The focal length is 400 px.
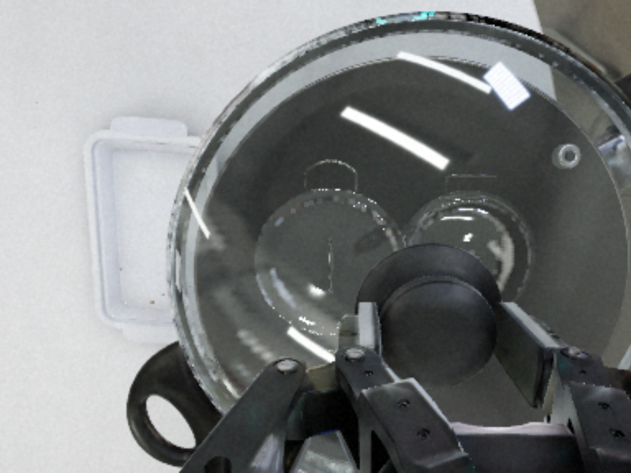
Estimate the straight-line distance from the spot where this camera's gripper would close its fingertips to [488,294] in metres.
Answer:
0.027

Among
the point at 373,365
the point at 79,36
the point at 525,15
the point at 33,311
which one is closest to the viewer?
the point at 373,365

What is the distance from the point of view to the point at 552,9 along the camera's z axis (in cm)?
90.0

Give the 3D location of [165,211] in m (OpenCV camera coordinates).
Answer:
(-0.121, -0.021, 0.338)

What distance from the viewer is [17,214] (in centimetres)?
35.4

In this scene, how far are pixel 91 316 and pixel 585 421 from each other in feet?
1.266

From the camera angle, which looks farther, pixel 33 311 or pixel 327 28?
pixel 33 311

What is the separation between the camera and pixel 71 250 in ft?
1.172

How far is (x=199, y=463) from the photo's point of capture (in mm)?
79

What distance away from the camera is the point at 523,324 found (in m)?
0.131

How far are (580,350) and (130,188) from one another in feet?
1.069

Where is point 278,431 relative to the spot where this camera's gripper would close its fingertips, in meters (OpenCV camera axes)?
(-0.056, 0.009, -0.070)

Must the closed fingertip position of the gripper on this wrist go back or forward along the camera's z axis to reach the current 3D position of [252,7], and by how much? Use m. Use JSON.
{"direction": "forward", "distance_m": 0.140}

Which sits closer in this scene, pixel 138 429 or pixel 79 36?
pixel 138 429

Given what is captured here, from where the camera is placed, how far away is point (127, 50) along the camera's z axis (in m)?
0.316

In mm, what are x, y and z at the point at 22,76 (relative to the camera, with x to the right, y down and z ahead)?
(-224, -123, 328)

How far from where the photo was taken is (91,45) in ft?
1.042

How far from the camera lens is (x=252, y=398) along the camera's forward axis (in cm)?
9.7

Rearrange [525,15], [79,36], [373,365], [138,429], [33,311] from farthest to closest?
[33,311]
[79,36]
[525,15]
[138,429]
[373,365]

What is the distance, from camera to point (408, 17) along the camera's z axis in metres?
0.163

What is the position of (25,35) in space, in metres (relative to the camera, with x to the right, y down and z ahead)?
(-0.216, -0.151, 0.321)

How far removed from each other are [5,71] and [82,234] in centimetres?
13.4

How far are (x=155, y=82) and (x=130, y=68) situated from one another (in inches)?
0.82

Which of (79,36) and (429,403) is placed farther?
(79,36)

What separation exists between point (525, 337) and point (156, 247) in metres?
0.297

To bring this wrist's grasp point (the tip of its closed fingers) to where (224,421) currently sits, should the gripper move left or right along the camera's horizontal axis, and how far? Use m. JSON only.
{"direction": "left", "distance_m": 0.067}

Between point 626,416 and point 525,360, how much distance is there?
5.1cm
